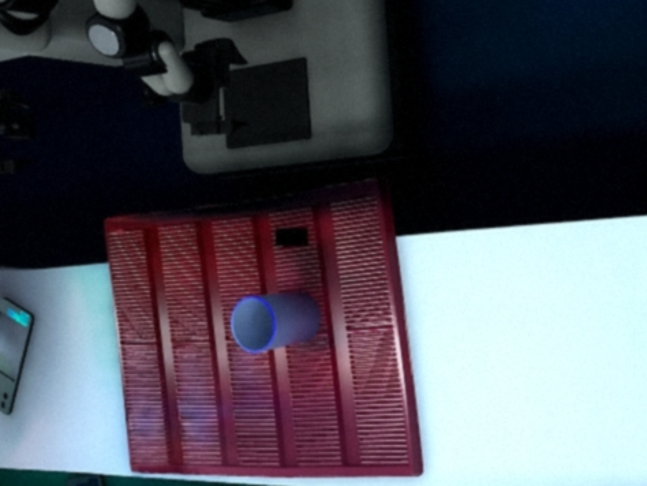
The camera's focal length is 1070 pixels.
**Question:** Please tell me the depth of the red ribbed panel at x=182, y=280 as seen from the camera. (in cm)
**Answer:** 140 cm.

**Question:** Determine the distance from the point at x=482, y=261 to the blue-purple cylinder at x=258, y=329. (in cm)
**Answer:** Roughly 28 cm in a straight line.

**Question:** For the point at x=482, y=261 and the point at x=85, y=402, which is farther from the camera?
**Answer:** The point at x=85, y=402, by depth.

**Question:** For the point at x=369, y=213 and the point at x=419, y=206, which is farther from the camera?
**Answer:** The point at x=419, y=206, it's more distant.

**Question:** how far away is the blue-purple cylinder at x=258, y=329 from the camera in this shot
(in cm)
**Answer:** It's roughly 127 cm from the lens.

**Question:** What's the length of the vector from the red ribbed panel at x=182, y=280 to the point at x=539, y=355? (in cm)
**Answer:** approx 50 cm

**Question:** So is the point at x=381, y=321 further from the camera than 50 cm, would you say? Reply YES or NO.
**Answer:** YES

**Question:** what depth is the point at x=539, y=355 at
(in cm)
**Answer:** About 113 cm.

